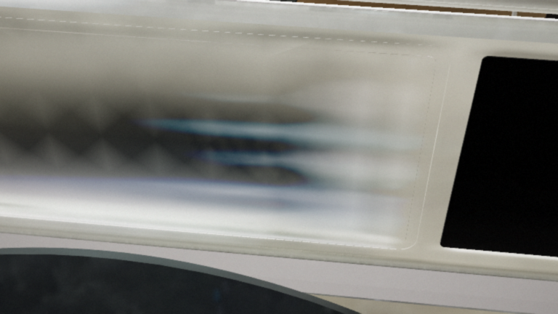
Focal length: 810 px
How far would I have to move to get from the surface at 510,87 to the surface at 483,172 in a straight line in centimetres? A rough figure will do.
6 cm

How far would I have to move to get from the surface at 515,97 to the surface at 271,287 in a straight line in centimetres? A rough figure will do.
18 cm

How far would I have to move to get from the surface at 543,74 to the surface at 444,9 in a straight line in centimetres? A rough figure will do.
202 cm

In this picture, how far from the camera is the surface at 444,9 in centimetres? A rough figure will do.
232 cm

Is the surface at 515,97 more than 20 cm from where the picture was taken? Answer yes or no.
yes

